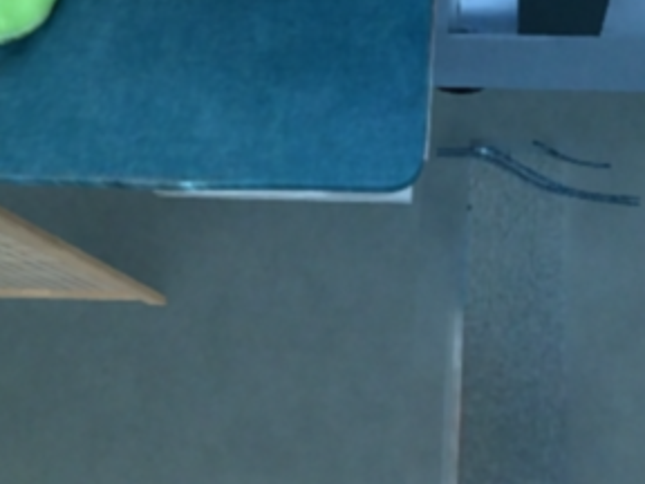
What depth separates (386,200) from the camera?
1.793 meters

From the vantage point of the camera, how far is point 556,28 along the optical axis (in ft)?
4.578

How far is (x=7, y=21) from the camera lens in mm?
1164

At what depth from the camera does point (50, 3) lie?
1187mm
